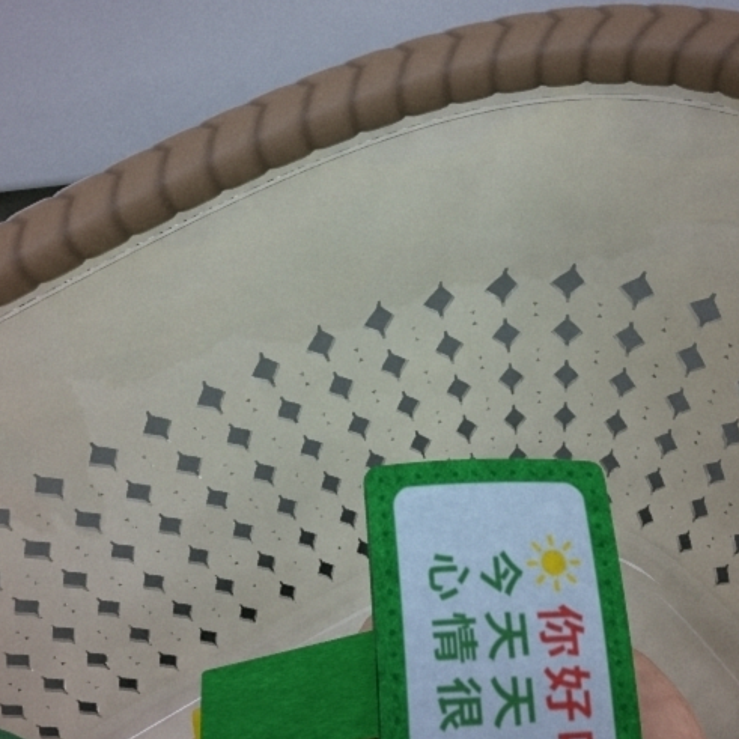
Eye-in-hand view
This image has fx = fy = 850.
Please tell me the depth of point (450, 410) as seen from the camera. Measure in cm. 20.3 centimetres
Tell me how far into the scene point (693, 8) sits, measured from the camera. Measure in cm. 12.5 centimetres
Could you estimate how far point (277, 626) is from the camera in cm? 23.7 centimetres
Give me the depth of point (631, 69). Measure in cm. 12.8 centimetres
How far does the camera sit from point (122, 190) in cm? 12.9 centimetres
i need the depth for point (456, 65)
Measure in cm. 13.1 centimetres
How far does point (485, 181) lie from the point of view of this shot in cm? 14.8 centimetres
